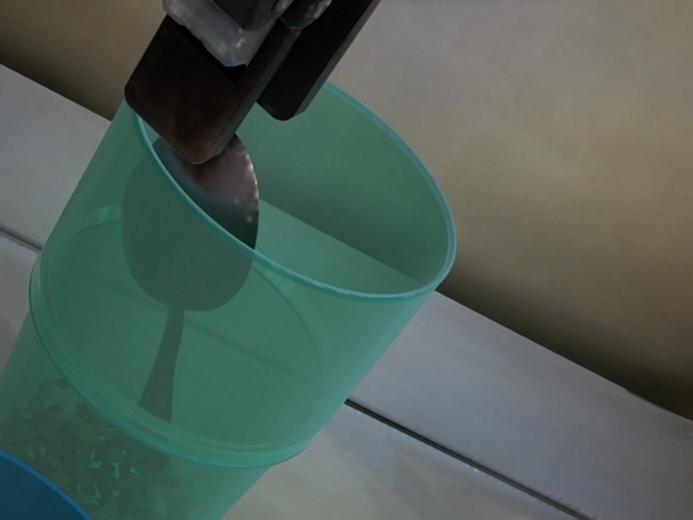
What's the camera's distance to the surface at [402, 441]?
511 millimetres

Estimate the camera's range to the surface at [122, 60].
601 millimetres

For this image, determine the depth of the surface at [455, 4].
571 millimetres

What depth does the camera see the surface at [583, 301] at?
655 millimetres

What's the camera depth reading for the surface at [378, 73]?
593 millimetres

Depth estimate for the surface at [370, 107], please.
604 millimetres

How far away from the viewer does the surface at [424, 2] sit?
572 millimetres

